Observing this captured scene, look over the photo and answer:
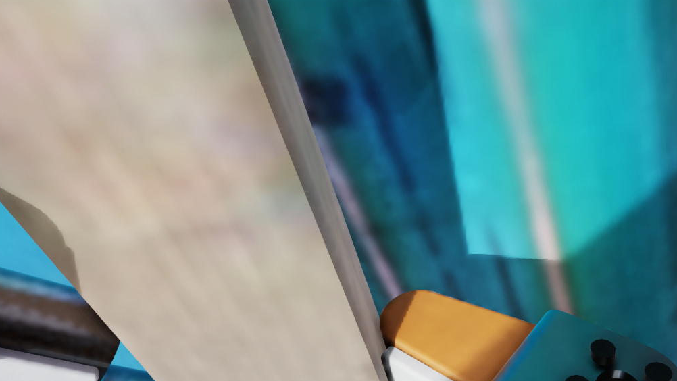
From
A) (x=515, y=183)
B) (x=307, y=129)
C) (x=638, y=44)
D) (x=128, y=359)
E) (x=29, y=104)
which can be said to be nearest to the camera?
(x=29, y=104)

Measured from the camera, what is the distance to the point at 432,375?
0.353 ft

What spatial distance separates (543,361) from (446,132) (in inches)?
2.34

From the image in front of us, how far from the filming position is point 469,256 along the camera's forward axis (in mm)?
163

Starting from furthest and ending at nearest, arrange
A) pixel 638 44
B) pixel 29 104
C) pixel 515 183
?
pixel 515 183
pixel 638 44
pixel 29 104

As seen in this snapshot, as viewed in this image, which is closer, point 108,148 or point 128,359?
point 108,148

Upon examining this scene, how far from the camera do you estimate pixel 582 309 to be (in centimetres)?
17.7

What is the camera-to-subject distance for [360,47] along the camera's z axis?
0.123 meters

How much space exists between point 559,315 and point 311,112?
69 millimetres

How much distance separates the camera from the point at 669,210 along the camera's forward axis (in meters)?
0.155

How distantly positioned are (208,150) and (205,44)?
1.5cm

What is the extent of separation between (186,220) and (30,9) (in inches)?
1.31

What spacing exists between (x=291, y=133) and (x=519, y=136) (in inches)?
3.03

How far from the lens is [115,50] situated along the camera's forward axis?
64 millimetres

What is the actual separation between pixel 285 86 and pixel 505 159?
0.253ft

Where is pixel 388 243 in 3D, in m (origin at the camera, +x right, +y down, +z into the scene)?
(0.014, 0.015, 0.161)

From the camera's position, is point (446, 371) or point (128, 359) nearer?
point (446, 371)

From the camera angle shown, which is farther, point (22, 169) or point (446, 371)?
point (446, 371)

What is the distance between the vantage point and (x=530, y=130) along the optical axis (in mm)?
135

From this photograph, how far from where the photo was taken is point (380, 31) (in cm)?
12.0

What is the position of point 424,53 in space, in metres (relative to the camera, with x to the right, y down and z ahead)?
(0.019, -0.030, 0.123)

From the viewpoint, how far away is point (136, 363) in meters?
0.206

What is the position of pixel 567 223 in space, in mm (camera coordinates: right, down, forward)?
(62, 9, 154)
